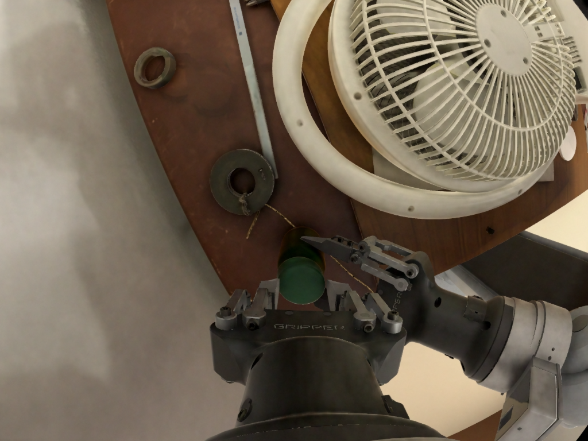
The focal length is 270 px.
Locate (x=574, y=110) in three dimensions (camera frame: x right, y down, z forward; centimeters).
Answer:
(42.8, -16.8, 22.1)

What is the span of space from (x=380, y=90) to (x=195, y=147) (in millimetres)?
209

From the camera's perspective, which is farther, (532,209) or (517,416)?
(532,209)

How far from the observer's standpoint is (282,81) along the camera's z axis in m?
0.192

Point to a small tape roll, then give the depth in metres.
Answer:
(171,66), 0.241 metres

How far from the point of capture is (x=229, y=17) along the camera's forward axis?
9.27 inches

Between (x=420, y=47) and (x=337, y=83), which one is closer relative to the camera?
(x=337, y=83)

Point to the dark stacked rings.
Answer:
(244, 157)

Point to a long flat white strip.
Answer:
(264,146)

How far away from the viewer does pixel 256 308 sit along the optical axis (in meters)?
0.123

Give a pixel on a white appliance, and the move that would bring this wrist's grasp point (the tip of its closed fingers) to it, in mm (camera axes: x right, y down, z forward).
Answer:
(513,56), offset (147, -169, -111)

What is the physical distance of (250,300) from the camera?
0.159 metres

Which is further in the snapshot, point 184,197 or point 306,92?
point 184,197

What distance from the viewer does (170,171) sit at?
288mm

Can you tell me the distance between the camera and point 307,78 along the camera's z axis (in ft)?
0.815

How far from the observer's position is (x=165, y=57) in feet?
0.767

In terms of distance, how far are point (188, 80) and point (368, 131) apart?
0.207 metres

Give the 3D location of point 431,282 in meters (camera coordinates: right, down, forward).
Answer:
(0.105, 0.047, 0.182)

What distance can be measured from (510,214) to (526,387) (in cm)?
27.5

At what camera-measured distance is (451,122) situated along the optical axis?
0.188 metres

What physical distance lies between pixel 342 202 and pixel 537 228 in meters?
1.511
